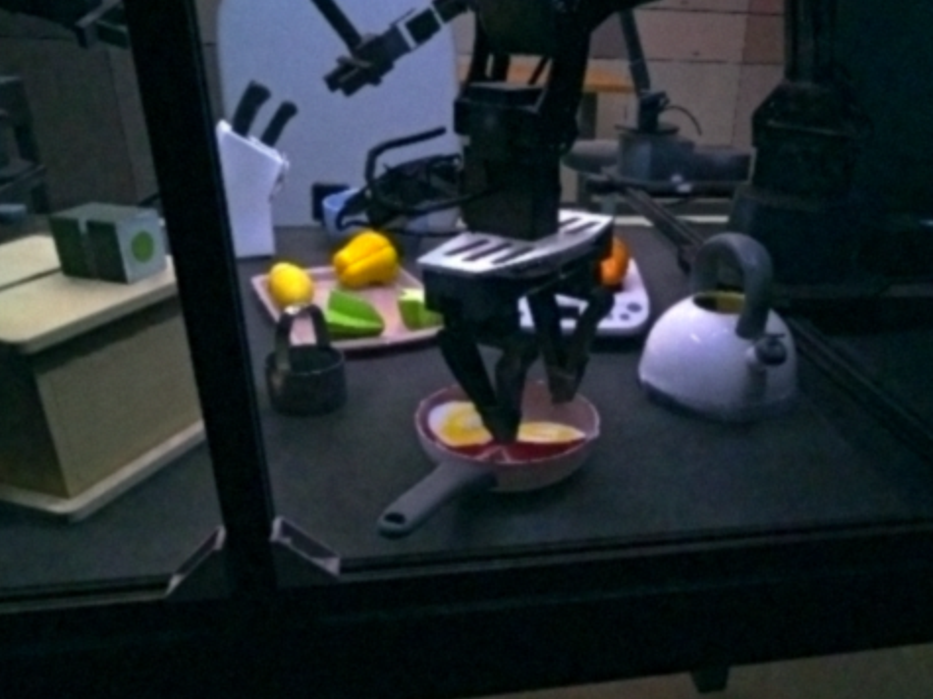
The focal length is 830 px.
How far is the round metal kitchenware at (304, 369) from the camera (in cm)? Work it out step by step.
True size ≈ 8.0 cm
Endpoints: (295, 302), (311, 415)
Size in pixels = √((311 - 295)² + (415 - 302)²) = 114 px
Depth = focal length × true size / size in pixels = 830 × 8.0 / 114 = 58.2 cm
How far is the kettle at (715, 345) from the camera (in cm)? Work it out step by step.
True size ≈ 14.0 cm
Endpoints: (715, 236), (715, 421)
Size in pixels = 421 - 236 = 185 px
Depth = focal length × true size / size in pixels = 830 × 14.0 / 185 = 62.8 cm
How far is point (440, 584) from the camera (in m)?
0.414
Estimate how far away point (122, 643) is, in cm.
38.6
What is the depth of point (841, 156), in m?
0.762
